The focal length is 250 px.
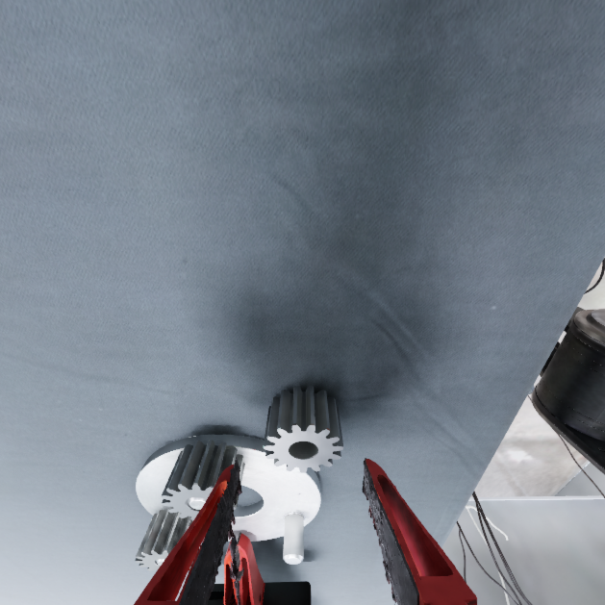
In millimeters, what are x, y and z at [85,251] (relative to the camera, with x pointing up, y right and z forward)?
(22, -94, 110)

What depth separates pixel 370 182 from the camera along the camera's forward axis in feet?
0.317

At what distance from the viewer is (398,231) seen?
0.346 feet

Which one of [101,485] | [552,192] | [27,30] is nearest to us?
[27,30]

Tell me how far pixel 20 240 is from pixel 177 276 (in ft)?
0.214

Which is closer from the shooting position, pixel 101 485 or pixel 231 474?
pixel 231 474

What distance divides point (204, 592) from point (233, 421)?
83mm

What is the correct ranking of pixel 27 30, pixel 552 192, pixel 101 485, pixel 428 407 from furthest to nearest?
1. pixel 101 485
2. pixel 428 407
3. pixel 552 192
4. pixel 27 30

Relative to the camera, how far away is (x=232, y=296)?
0.395 ft

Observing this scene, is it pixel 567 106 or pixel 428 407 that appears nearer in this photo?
pixel 567 106

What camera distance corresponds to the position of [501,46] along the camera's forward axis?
0.078 m

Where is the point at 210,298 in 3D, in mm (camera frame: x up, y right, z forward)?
(2, -44, 121)

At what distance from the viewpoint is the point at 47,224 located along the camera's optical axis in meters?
0.105

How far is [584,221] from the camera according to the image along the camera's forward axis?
0.338 ft

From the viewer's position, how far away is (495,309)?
0.123 m

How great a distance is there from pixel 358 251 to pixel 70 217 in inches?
4.70

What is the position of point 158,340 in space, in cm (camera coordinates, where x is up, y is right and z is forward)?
(-1.9, -7.5, 13.3)

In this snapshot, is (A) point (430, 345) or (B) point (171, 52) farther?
(A) point (430, 345)

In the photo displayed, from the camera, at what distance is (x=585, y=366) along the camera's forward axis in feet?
1.130

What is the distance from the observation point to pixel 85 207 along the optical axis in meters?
0.102

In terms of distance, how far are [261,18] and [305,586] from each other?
39.0 cm

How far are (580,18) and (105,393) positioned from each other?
0.255 metres

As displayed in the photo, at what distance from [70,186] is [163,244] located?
0.038 meters
